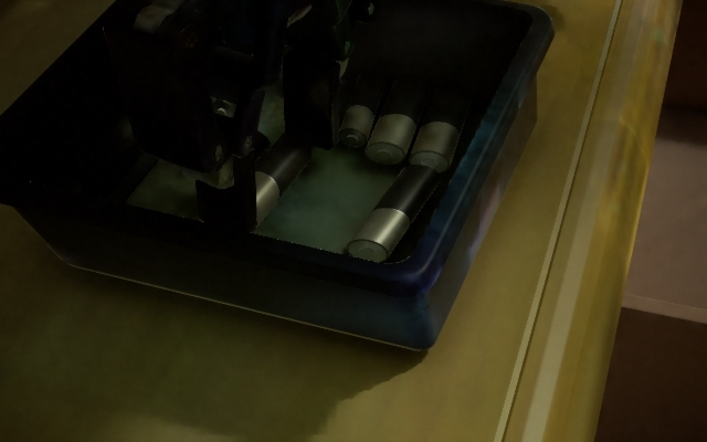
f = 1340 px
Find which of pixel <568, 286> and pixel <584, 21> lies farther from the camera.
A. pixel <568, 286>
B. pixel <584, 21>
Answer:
B. pixel <584, 21>
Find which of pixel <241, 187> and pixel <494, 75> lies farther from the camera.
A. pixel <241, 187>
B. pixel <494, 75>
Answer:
B. pixel <494, 75>
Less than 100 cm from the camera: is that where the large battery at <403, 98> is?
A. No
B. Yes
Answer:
B. Yes
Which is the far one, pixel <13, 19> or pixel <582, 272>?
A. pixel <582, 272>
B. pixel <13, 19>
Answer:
B. pixel <13, 19>
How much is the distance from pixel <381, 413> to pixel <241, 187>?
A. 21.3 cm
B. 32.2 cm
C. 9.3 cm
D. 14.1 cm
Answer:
C. 9.3 cm
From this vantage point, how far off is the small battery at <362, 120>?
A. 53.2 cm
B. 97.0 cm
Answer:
A. 53.2 cm
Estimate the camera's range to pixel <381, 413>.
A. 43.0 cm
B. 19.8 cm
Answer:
A. 43.0 cm
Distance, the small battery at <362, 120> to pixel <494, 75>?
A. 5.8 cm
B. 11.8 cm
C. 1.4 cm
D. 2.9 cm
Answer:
A. 5.8 cm
